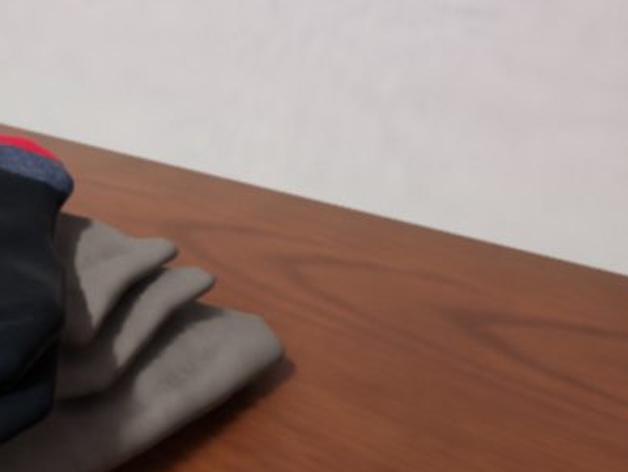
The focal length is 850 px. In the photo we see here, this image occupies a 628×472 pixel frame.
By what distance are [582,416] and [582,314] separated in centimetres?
10.4

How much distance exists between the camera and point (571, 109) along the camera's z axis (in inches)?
22.42

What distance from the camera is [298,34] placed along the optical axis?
0.63m

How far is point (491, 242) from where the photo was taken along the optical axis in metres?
0.61

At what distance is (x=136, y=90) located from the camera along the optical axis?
704mm

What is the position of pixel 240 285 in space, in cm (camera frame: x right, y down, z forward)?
(-4.8, 3.0, 52.5)

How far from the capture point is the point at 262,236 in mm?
595

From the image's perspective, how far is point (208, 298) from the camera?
50.6 cm

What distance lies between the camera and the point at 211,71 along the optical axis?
2.188ft

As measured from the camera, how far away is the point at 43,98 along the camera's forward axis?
2.470ft

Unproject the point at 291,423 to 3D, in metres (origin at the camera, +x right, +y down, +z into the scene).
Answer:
(-0.013, 0.087, 0.405)

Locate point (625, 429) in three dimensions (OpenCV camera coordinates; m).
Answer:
(0.130, 0.088, 0.435)

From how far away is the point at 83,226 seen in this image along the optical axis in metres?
0.42
